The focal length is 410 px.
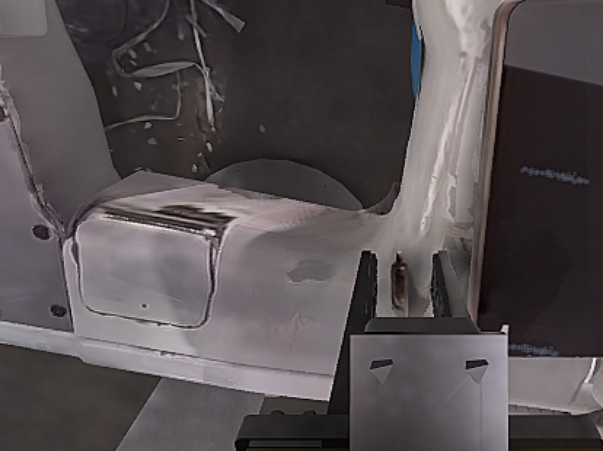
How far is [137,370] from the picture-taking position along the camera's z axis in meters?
0.27

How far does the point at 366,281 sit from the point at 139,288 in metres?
0.13

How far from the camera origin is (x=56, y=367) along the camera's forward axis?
4.949ft

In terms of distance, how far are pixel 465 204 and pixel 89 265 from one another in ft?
0.62

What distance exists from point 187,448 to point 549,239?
528mm

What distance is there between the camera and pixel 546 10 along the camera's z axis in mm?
122

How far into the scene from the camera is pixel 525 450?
86mm

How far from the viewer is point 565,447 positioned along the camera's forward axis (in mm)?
85

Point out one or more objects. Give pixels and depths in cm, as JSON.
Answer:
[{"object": "grey strip", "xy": [149, 73], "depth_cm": 100.7}, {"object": "smartphone", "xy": [552, 175], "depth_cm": 14.7}]

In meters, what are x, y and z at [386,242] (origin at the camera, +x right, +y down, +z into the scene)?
(0.050, 0.008, 0.219)

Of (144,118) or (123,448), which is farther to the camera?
(144,118)

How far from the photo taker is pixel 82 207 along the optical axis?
24.2 centimetres

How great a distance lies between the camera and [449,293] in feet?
0.48

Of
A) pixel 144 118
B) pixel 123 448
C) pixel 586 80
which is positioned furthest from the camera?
pixel 144 118

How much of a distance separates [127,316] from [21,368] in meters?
1.53

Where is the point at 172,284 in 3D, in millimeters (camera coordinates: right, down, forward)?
(-61, 29, 237)

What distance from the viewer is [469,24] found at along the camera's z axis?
0.474ft

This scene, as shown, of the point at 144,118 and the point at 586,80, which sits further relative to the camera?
the point at 144,118
